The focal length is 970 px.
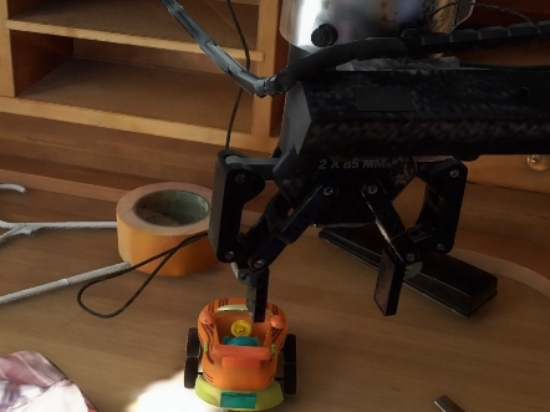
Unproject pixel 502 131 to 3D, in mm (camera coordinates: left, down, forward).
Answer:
(-102, -34, 445)

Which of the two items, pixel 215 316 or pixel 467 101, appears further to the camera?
pixel 215 316

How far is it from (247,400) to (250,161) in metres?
0.317

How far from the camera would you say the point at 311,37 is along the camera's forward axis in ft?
1.536

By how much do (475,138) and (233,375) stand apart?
1.307ft

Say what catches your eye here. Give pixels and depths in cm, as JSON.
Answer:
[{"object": "orange toy car", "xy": [245, 380], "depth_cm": 78.5}, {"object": "black keyboard cable", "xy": [166, 259], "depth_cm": 87.3}]

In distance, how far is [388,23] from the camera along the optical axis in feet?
1.531

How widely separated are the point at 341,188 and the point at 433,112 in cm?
11.6

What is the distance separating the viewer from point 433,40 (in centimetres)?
45.8

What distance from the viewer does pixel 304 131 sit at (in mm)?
420

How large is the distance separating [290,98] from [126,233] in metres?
0.566

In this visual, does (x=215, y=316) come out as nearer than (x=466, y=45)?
No

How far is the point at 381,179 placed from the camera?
1.786 ft

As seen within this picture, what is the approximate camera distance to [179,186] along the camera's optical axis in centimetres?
105.3

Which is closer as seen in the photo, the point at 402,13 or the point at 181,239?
the point at 402,13

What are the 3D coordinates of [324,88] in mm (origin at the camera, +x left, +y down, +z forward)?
(-21, -52, 429)

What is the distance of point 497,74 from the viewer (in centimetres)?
46.3

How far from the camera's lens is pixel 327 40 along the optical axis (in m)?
0.468
